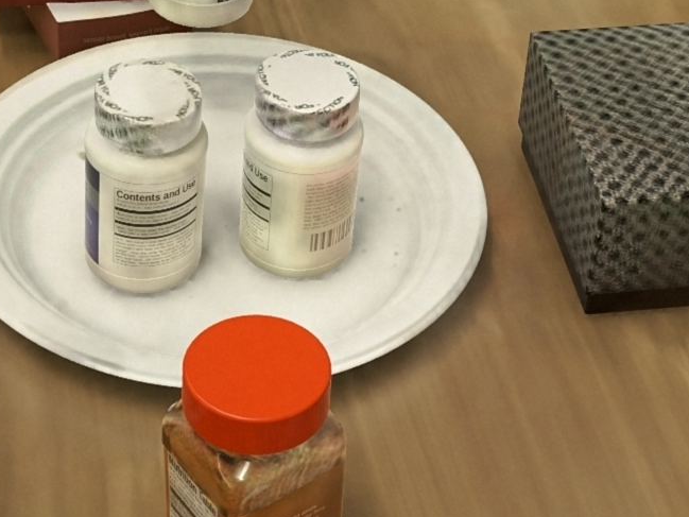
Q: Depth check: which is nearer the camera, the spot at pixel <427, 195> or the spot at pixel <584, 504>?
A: the spot at pixel <584, 504>
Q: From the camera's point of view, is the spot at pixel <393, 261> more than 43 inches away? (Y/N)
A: N
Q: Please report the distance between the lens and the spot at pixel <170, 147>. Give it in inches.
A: 24.8 inches
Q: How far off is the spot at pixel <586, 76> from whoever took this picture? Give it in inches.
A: 27.5 inches
